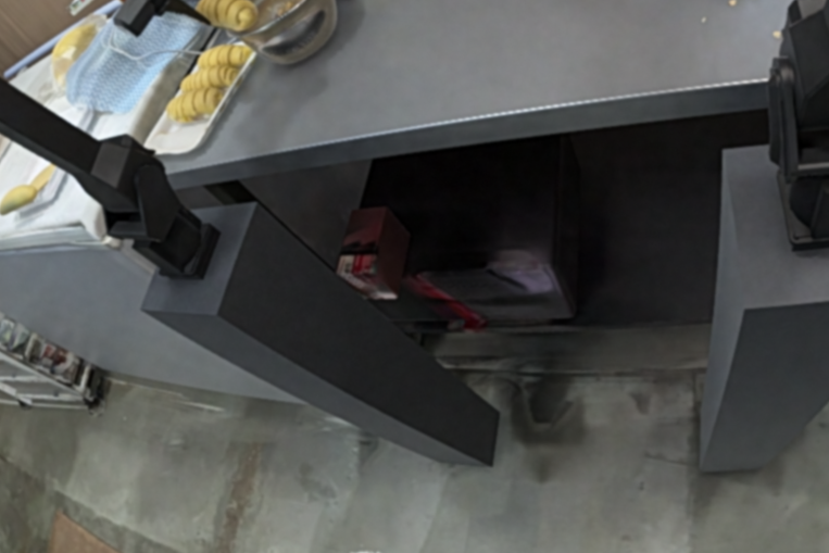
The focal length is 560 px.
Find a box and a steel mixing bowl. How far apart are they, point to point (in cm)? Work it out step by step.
Box: at (367, 233), depth ~ 97.8 cm
Steel mixing bowl: at (286, 7), depth ~ 79.9 cm
Difference in the image plane ~ 36.9 cm
Depth difference = 97.8 - 79.9 = 17.9 cm
Distance = sqrt(difference in the image plane**2 + depth difference**2) = sqrt(36.9**2 + 17.9**2) = 41.0 cm
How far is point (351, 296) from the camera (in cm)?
76.7
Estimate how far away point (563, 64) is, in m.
0.539
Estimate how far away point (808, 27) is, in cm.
24.4
